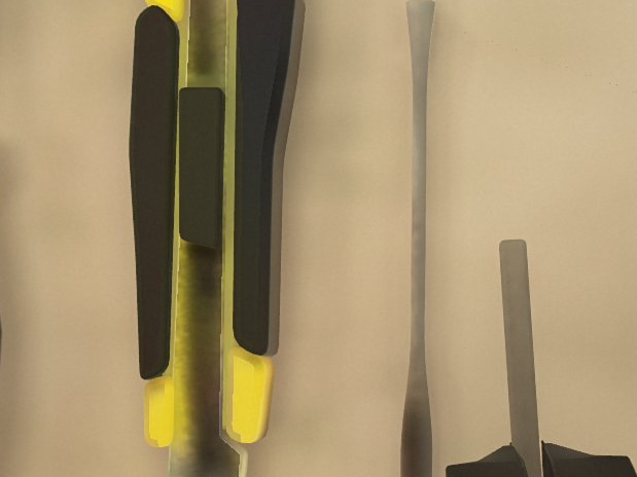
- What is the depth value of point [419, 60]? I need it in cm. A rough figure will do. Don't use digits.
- Twenty-nine centimetres
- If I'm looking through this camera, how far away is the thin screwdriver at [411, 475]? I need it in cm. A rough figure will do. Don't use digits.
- Twenty-eight centimetres
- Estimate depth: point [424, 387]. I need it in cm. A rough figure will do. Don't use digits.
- Twenty-eight centimetres
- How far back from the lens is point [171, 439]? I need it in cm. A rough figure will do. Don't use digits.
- Twenty-eight centimetres
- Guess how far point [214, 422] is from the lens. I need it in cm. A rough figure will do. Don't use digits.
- Twenty-eight centimetres
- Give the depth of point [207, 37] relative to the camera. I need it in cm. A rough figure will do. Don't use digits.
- Twenty-nine centimetres
